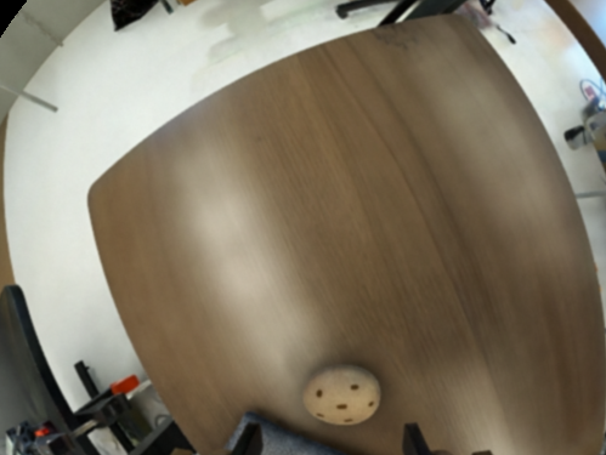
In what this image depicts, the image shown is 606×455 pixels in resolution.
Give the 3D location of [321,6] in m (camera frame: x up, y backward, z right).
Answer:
(1.023, -0.986, 0.046)

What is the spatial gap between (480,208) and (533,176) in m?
0.07

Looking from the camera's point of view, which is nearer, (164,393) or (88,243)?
(164,393)

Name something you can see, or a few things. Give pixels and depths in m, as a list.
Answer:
- tan spotted toy (332, 398): 0.154 m

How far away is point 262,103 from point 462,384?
0.29m

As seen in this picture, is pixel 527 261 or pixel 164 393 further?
pixel 164 393

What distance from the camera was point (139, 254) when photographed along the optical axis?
21.9 cm

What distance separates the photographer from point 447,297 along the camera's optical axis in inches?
7.12

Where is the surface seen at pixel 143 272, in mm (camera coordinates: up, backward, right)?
(-37, -217, -144)

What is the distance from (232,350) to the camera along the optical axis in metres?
0.20

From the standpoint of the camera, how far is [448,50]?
19.6 cm

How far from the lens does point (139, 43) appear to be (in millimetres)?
1120

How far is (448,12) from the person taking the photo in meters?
0.20

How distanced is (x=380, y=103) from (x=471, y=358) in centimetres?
22.0

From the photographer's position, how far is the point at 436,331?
7.07 inches

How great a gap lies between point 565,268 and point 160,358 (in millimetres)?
381

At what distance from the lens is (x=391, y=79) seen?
0.659 ft

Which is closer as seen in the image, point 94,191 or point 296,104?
point 296,104
